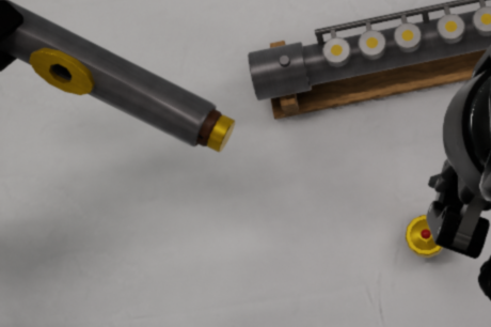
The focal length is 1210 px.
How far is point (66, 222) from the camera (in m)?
0.972
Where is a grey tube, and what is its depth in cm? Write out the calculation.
Location: (177, 115)
Edges: (11, 33), (201, 128)
Size in pixels = sqrt((201 - 11)^2 + (128 - 33)^2) = 212 px
Real size: about 14.0 cm
Depth = focal length * real size / size in pixels = 1210 * 14.0 / 212 = 79.9 cm
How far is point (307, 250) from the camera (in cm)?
94.9
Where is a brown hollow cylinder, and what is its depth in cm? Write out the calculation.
Location: (210, 125)
Edges: (200, 145), (216, 110)
Size in pixels = sqrt((216 - 200)^2 + (145 - 110)^2) = 38 px
Real size: about 2.5 cm
Depth = focal length * real size / size in pixels = 1210 * 2.5 / 38 = 79.6 cm
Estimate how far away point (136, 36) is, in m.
1.014
